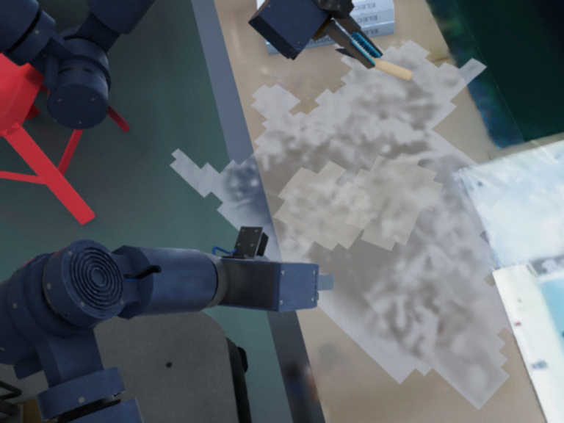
[INFO] the small knife at (407,75) depth (from camera): 91.6 centimetres
[INFO] distance from camera to the white product box at (373,31): 112.6 centimetres
[INFO] the spot at (166,410) distance to camera: 122.5 centimetres
[INFO] d(the small knife at (407,75), the white product box at (373,31)): 24.1 centimetres
[INFO] the spot at (11,417) to the spot at (102,45) straight line: 71.9 centimetres
[INFO] the spot at (102,45) depth: 90.9 centimetres
